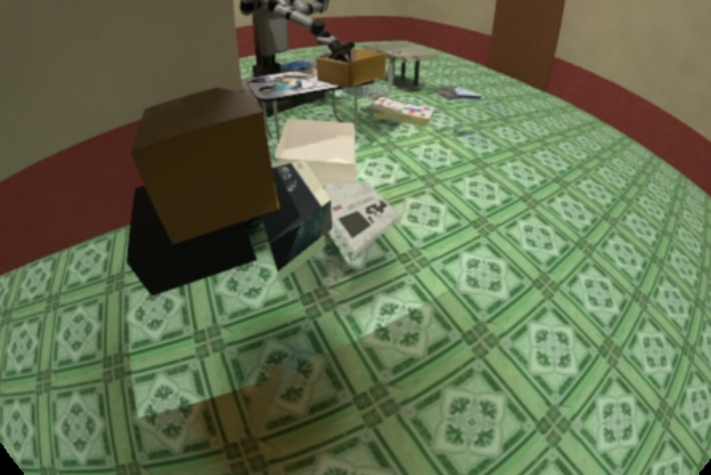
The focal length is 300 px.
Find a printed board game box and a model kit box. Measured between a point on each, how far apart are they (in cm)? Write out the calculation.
Printed board game box: at (399, 107), depth ≈ 175.5 cm
Model kit box: at (289, 230), depth ≈ 78.8 cm
Difference across the image ≈ 76.7 cm
Depth difference = 175.5 - 78.8 = 96.7 cm
Total distance = √(difference across the image² + depth difference²) = √(76.7² + 96.7²) = 123.4 cm
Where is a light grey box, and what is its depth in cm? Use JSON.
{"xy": [362, 222], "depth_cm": 102.1}
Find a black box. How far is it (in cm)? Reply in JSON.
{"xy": [233, 249], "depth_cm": 83.2}
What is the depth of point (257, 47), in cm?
171.9
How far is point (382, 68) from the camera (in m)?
1.422
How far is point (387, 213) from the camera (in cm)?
106.2
